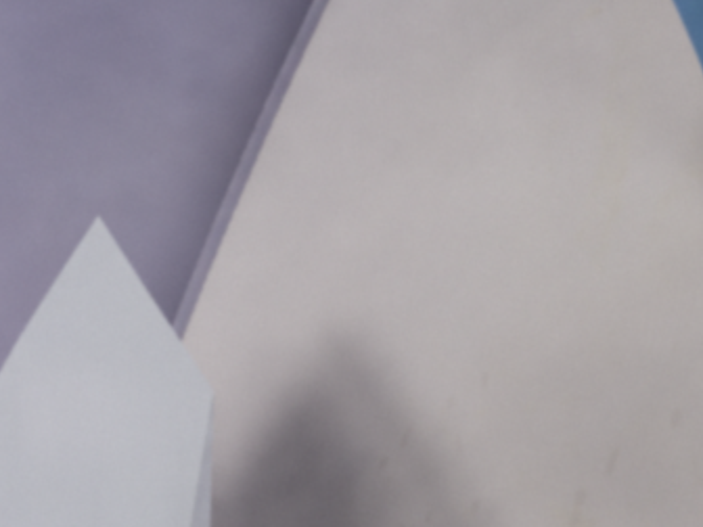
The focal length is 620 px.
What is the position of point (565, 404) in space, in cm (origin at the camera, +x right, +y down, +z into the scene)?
(5.7, 3.5, 15.5)

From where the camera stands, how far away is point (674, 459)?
0.124 metres

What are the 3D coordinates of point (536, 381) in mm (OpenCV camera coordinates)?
(52, 31, 166)

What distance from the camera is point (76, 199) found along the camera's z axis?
1.258ft

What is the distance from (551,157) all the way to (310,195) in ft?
0.507

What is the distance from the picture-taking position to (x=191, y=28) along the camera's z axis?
0.457 m

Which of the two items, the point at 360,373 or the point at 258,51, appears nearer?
the point at 360,373

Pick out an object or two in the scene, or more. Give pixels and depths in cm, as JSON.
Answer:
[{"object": "sheet music page", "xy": [114, 467], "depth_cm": 14.1}]

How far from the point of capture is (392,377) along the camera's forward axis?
21.2 cm

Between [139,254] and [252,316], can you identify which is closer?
[252,316]

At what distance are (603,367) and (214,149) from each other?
36.2 centimetres

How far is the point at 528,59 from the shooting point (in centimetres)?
24.3

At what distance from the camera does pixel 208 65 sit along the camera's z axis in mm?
461

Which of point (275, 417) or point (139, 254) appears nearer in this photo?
point (275, 417)

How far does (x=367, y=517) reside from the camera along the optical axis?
18.7 cm

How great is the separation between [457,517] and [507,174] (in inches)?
4.73

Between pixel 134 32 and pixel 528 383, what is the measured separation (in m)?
0.391

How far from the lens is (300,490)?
0.717 ft
